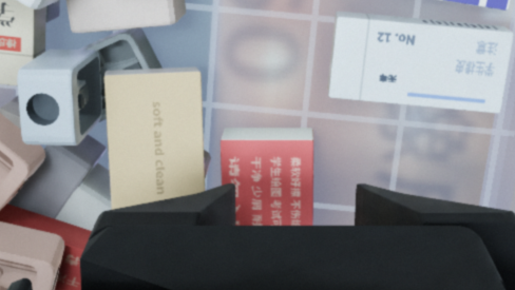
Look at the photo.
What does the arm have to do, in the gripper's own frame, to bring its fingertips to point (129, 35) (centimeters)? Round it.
left by 5 centimeters / up by 5 centimeters / forward by 1 centimeter
